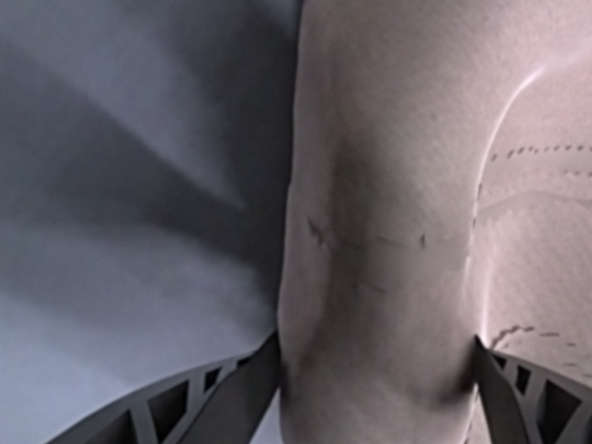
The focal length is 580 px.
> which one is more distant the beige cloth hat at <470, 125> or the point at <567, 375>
the point at <567, 375>
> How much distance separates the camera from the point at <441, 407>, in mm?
about 109 mm
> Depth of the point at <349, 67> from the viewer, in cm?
about 10.0 cm
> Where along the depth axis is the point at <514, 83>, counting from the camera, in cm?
about 10.0 cm
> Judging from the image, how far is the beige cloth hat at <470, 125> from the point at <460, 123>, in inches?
about 0.1 in
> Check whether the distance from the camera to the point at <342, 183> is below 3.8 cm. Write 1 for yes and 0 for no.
0
